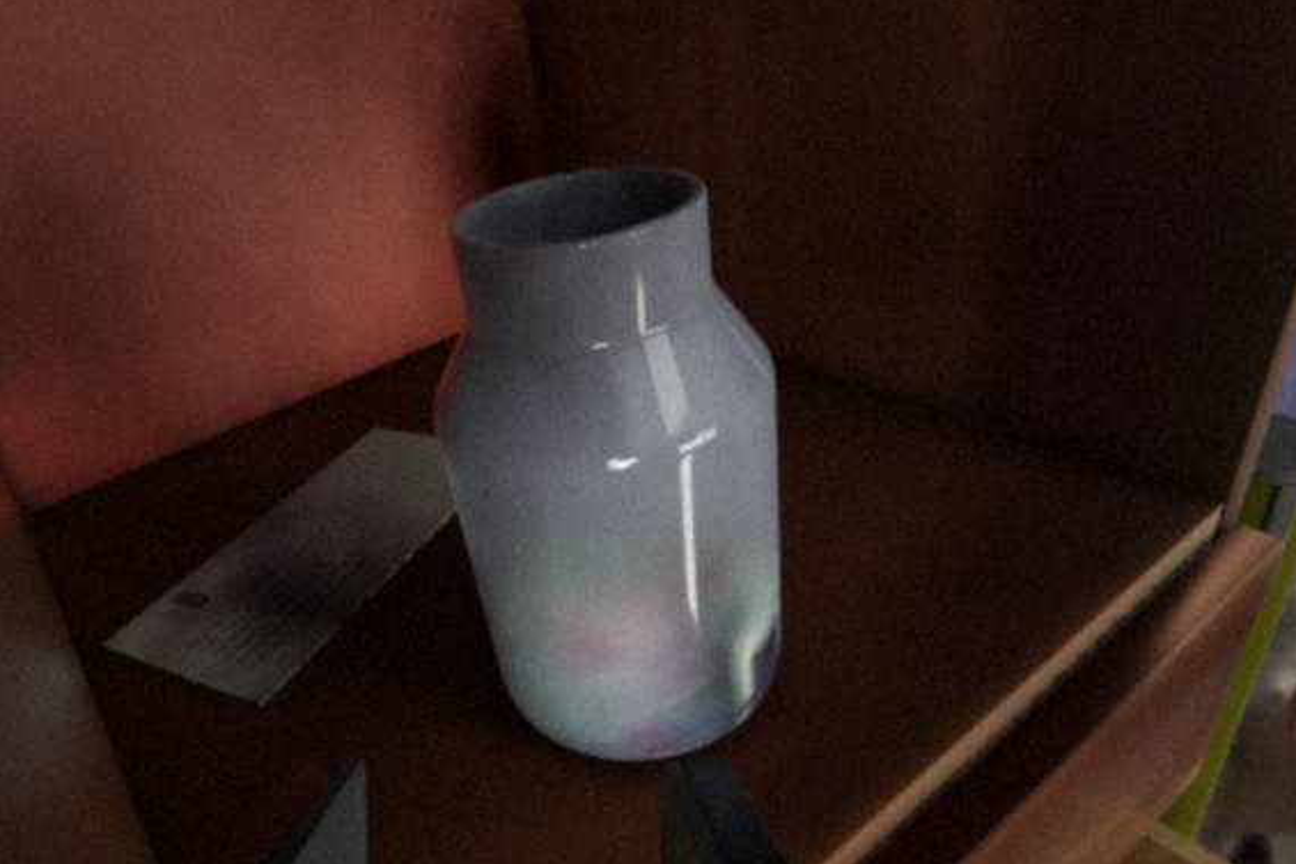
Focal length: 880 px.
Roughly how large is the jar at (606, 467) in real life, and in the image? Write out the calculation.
Real span ≈ 15.8 cm
Edges: (595, 167), (618, 760)
Span in the image = √((618 − 595)² + (760 − 167)²) = 593 px
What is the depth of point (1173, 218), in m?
0.273
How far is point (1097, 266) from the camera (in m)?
0.298
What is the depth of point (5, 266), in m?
0.387
